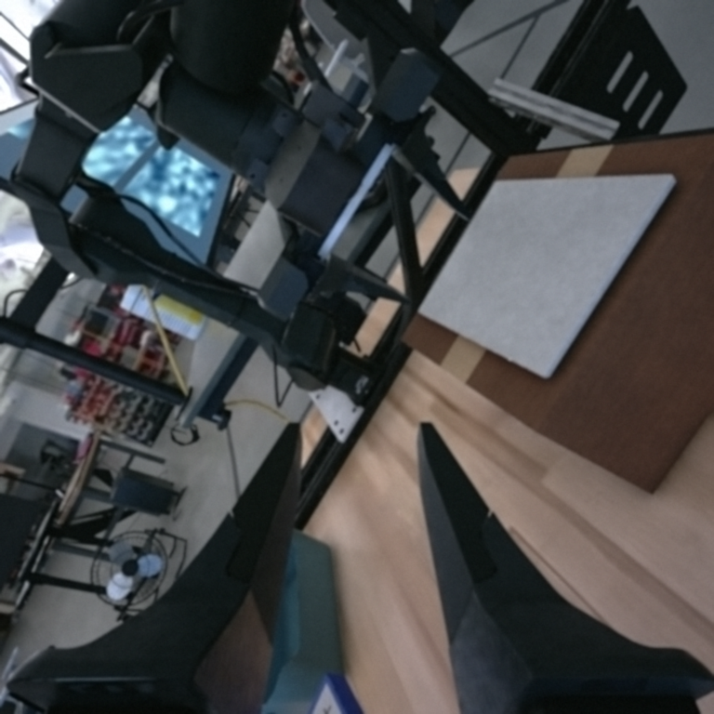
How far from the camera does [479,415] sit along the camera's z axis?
1.587 feet

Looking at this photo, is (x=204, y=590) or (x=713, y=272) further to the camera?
(x=713, y=272)

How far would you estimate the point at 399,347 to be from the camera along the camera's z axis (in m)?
0.633

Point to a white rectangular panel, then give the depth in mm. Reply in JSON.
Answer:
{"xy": [501, 278], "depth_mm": 330}

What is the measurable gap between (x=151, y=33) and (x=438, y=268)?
478 millimetres

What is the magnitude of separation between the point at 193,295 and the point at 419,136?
326mm

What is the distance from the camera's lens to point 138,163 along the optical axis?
1.027 m

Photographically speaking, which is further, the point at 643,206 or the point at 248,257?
the point at 248,257

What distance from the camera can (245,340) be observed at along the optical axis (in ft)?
3.145

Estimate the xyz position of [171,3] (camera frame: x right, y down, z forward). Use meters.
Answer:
(-0.089, -0.169, 0.223)

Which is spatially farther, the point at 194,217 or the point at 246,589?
the point at 194,217

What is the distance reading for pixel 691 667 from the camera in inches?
2.64

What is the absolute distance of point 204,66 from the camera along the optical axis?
0.810 ft

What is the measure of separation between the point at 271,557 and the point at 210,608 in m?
0.024

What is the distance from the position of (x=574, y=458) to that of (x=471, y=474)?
0.355ft

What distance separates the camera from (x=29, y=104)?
916 millimetres

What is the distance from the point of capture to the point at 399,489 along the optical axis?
0.539 meters

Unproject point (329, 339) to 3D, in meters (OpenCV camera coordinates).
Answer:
(-0.035, -0.022, 0.597)
